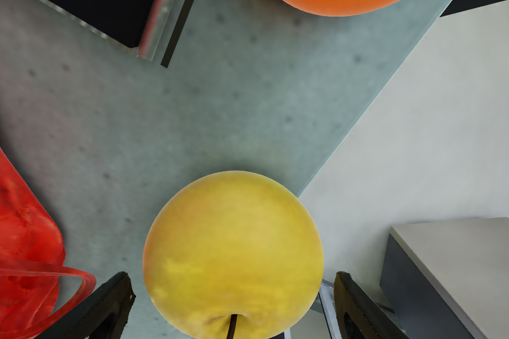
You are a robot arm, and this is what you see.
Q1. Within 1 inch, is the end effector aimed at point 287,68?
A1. no

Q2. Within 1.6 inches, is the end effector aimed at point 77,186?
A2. no

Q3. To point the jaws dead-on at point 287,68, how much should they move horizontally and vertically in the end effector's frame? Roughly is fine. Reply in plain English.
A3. In the gripper frame, pointing the fingers straight at point 287,68 calls for a shift of 1 inch right and 3 inches up.

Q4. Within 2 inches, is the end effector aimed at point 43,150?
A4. no

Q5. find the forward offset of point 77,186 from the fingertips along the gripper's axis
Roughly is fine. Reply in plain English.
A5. The gripper's remaining advance to be level with point 77,186 is 2 inches.

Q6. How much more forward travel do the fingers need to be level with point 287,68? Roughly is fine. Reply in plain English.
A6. Counting only the direction the gripper points, point 287,68 is ahead of the jaw tips by 2 inches.

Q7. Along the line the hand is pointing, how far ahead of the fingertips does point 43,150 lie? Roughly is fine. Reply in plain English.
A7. The axial distance from the jaws to point 43,150 is 2 inches.

